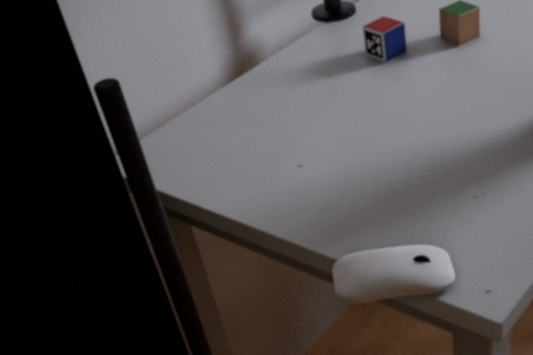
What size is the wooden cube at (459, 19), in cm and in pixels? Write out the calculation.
Physical size ≈ 6.5 cm
Edges: (459, 0), (459, 46)
Size in pixels = 46 - 0 = 46 px
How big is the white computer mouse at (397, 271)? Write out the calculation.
Physical size ≈ 10.5 cm
Edges: (334, 281), (451, 264)
Size in pixels = √((451 - 334)² + (281 - 264)²) = 118 px
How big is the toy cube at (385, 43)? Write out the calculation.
Physical size ≈ 6.4 cm
Edges: (382, 16), (387, 61)
Size in pixels = √((387 - 382)² + (61 - 16)²) = 45 px
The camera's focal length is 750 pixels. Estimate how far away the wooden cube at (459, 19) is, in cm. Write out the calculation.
Depth = focal length × physical size / size in pixels = 750 × 6.5 / 46 = 106.0 cm
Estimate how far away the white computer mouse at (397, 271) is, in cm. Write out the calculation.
Depth = focal length × physical size / size in pixels = 750 × 10.5 / 118 = 66.7 cm
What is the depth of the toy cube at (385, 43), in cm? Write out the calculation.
Depth = focal length × physical size / size in pixels = 750 × 6.4 / 45 = 106.7 cm
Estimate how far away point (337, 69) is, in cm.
99.9
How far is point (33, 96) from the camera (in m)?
0.607
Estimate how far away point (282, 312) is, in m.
1.485
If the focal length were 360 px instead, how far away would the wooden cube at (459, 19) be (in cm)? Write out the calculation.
Depth = focal length × physical size / size in pixels = 360 × 6.5 / 46 = 50.9 cm
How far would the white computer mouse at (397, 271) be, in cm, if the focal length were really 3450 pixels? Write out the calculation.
Depth = focal length × physical size / size in pixels = 3450 × 10.5 / 118 = 307.0 cm
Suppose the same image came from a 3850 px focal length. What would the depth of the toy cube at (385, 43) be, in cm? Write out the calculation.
Depth = focal length × physical size / size in pixels = 3850 × 6.4 / 45 = 547.6 cm
